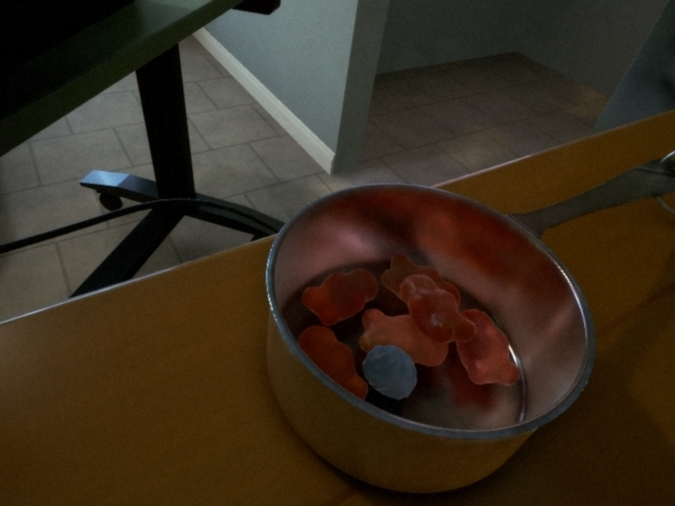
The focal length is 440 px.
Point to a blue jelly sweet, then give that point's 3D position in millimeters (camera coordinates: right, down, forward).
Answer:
(397, 365), at (14, 26, 104)

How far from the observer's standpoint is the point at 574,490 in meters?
0.104

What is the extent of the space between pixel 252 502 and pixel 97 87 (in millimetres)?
488

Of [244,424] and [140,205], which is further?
[140,205]

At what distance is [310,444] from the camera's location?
9.9 centimetres

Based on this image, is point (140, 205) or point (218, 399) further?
point (140, 205)

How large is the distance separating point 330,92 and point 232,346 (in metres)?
1.572

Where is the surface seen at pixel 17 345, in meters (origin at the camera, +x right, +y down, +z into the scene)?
(-0.083, 0.024, 0.110)

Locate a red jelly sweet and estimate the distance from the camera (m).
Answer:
[427,299], 0.114 m

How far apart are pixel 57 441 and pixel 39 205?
1.609 meters

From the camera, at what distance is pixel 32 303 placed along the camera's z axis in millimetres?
1140

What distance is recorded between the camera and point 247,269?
139 millimetres

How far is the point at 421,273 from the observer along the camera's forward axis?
131 millimetres

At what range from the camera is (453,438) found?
0.075 m

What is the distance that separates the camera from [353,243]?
0.450ft

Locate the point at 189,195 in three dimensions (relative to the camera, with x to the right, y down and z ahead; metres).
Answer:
(-0.429, -0.167, 1.261)

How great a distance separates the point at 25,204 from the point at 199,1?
114.8cm

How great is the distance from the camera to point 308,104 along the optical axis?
172.7 centimetres

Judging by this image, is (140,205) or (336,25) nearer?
(140,205)
